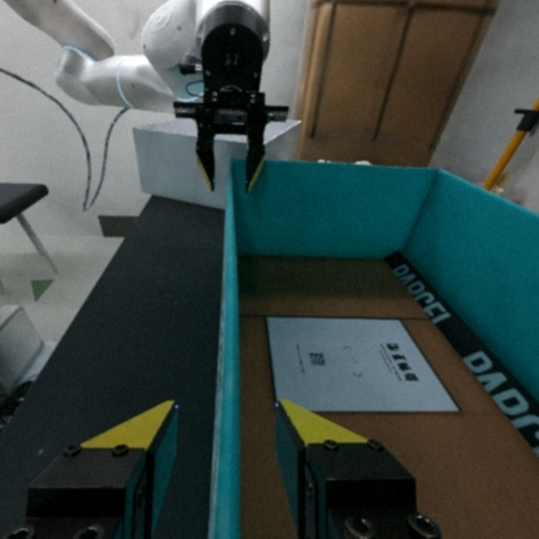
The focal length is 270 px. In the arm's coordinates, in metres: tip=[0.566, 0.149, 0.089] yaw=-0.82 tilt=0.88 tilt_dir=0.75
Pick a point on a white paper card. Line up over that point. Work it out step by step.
White paper card: pixel (301, 361)
Going straight down, the gripper lands at: (223, 491)
Offset right in the image ≈ 0.077 m
Offset up in the image ≈ 0.117 m
Image right, in the arm's axes = (cos(yaw), sin(yaw)) = (cos(-0.82), sin(-0.82)) = (0.682, -0.731)
Image up, in the arm's axes = (-sin(yaw), cos(yaw)) = (0.731, 0.682)
Move = offset right · image right + offset up · image up = 0.077 · (0.682, -0.731) + 0.117 · (0.731, 0.682) = (0.138, 0.024) m
Goal = tip + move = (0.566, 0.149) + (0.138, 0.024) = (0.704, 0.173) m
Length of the move = √(0.138² + 0.024²) = 0.140 m
Lined up before the move (within 0.02 m)? 0.140 ≥ 0.02, so no
